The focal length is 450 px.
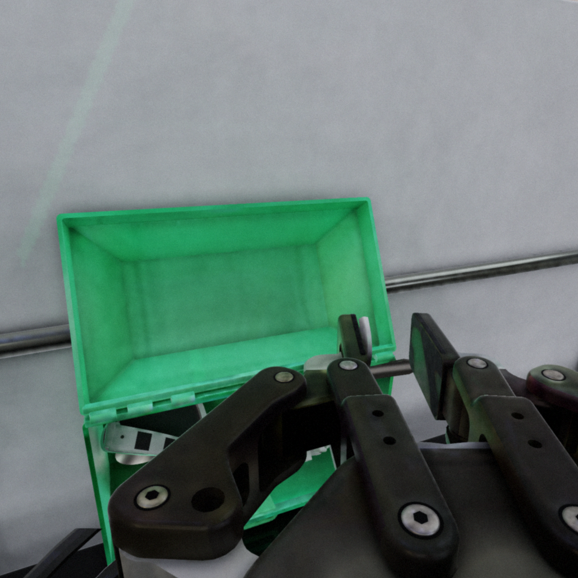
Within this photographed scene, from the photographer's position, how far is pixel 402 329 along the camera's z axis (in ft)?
0.972

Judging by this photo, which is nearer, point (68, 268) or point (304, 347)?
point (68, 268)

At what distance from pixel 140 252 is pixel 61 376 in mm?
78

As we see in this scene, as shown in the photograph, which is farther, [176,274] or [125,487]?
[176,274]

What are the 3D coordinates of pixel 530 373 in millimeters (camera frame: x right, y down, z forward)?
(65, 22, 119)

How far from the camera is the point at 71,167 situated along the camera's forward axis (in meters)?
0.188

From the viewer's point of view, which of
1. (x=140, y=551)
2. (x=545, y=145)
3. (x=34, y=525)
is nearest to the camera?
(x=140, y=551)

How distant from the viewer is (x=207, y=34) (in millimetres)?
189

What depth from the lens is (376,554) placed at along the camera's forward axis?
0.071 meters

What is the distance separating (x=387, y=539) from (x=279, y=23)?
8.04 inches

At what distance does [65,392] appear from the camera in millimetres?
223

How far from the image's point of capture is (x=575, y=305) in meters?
0.361

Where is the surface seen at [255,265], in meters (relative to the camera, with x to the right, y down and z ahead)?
(-0.017, -0.012, 0.218)

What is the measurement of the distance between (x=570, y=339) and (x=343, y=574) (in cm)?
38.3

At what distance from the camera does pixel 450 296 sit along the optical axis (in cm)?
30.2

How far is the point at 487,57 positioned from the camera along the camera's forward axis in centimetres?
24.5

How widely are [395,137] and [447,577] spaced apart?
0.714 ft

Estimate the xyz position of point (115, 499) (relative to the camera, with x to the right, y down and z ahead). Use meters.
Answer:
(-0.031, 0.038, 0.081)

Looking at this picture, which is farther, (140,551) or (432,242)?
(432,242)

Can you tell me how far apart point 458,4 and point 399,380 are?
22.7 centimetres

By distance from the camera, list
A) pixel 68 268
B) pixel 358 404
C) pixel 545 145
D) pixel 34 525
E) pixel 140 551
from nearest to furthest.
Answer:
pixel 140 551 → pixel 358 404 → pixel 68 268 → pixel 34 525 → pixel 545 145

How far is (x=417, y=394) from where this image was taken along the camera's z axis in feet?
1.070
